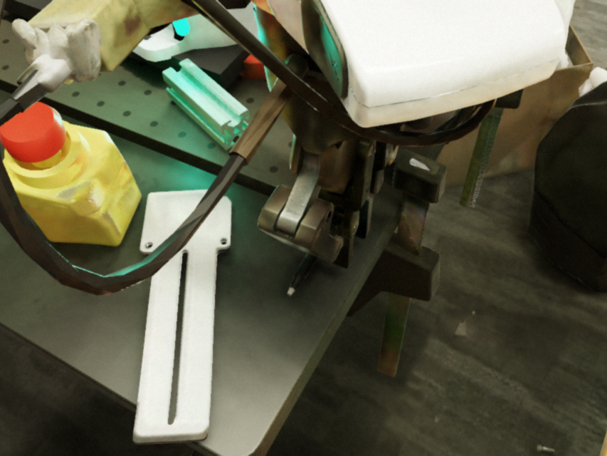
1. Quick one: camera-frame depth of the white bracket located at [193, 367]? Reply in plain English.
I'd say 0.354 m.
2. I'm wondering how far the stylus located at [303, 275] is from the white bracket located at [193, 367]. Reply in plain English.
It comes to 0.085 m.
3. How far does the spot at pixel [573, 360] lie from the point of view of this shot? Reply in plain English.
1.163 m or so.
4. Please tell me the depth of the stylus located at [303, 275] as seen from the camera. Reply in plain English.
The depth is 0.384 m.
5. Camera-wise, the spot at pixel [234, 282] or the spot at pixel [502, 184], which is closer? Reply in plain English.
That would be the spot at pixel [234, 282].
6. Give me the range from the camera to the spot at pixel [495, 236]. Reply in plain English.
Roughly 1.331 m from the viewpoint.
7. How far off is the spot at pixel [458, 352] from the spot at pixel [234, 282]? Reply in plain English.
It comes to 0.878 m.
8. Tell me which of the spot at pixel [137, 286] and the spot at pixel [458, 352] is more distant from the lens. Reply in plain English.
My answer is the spot at pixel [458, 352].
